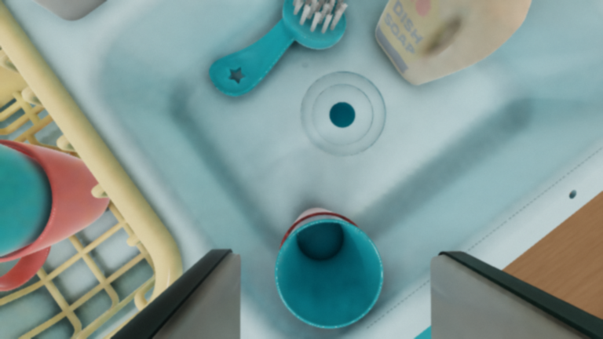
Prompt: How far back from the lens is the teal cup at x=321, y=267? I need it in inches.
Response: About 5.1 inches

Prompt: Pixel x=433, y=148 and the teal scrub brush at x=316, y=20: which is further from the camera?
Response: Pixel x=433, y=148

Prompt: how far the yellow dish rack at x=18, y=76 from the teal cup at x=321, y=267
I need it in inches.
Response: About 8.0 inches

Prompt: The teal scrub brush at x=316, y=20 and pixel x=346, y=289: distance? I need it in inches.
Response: About 5.7 inches

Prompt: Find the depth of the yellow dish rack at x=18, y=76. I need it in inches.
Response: About 5.0 inches

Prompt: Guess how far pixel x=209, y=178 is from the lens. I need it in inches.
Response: About 5.5 inches

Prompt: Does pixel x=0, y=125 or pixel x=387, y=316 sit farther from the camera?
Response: Pixel x=0, y=125

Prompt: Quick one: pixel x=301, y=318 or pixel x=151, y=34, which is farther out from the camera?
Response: Pixel x=151, y=34

